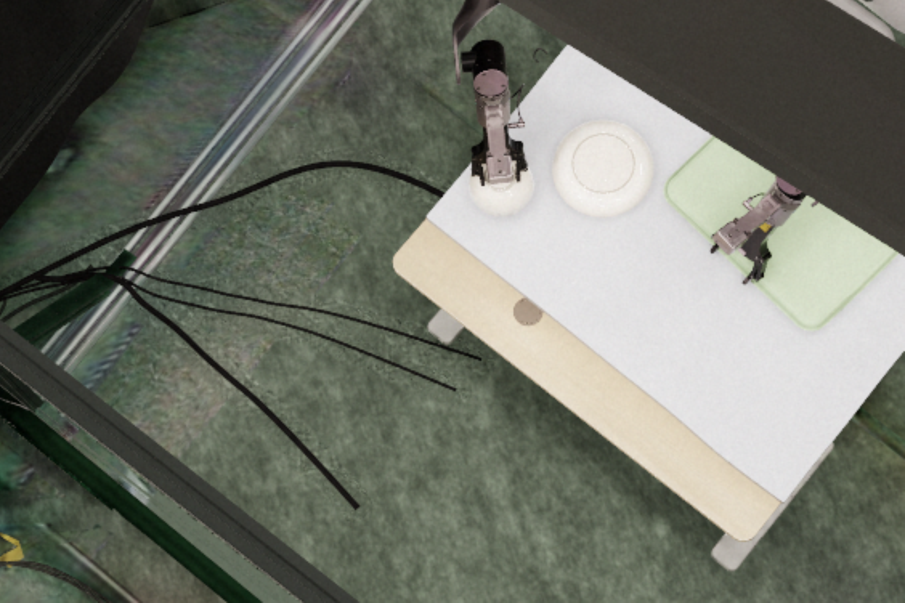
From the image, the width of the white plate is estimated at 0.6 ft.
